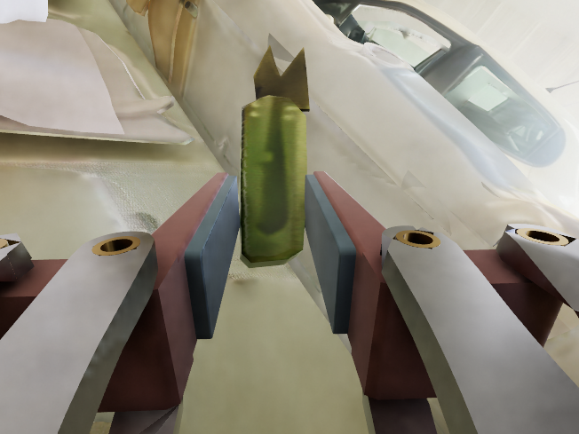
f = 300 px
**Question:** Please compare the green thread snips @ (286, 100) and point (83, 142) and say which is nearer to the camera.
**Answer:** Going with the green thread snips @ (286, 100).

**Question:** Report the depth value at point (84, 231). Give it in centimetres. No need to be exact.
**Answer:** Maybe 20 cm.

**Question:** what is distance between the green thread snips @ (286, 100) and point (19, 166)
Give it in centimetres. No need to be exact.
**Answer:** I get 21 cm.

